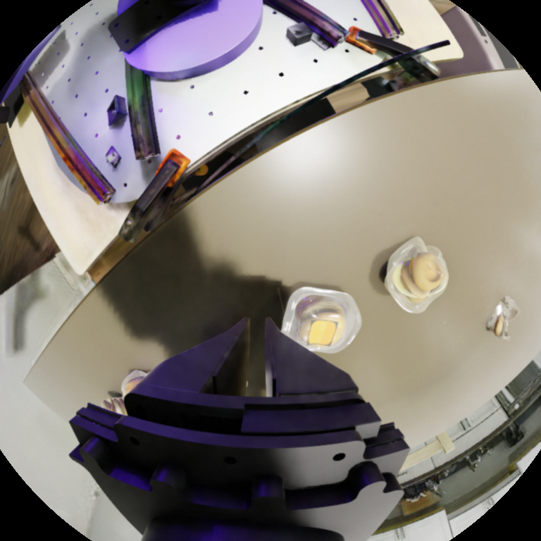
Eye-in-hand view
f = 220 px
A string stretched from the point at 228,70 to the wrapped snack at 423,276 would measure 9 inches.
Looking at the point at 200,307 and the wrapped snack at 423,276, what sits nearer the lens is the wrapped snack at 423,276.
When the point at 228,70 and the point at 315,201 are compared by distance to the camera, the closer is the point at 315,201.
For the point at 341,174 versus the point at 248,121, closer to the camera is the point at 341,174.
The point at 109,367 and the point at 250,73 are 13 inches apart.
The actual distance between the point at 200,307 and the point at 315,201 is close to 4 inches.
